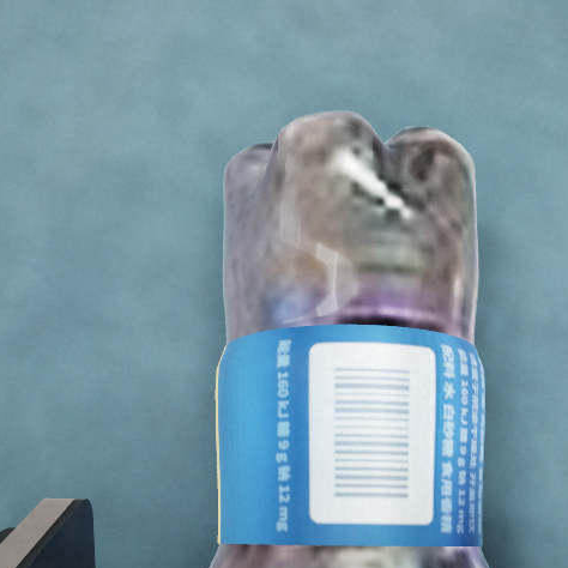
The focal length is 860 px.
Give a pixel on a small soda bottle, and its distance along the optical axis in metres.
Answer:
(390, 378), 0.159 metres

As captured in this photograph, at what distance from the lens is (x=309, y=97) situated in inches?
9.55

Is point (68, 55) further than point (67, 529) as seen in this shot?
Yes

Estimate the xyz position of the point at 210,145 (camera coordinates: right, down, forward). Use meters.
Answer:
(-0.020, -0.038, 0.241)

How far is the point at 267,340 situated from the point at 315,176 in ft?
0.111

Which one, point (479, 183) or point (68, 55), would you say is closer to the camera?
point (479, 183)

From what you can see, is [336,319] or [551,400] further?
[551,400]

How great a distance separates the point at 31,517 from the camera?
0.132 meters

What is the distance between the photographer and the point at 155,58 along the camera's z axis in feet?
0.820

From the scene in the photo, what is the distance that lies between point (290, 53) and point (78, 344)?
0.330 feet

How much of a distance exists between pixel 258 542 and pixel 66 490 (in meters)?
0.075

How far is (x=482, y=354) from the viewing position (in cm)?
21.8

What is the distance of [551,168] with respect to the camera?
0.758 ft

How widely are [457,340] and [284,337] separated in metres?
0.035

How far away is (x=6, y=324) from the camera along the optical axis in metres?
0.230

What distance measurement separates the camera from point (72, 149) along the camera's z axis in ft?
0.799

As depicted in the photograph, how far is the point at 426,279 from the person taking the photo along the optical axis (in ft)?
0.553

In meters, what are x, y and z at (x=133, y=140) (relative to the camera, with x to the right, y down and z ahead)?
(-0.042, -0.040, 0.243)
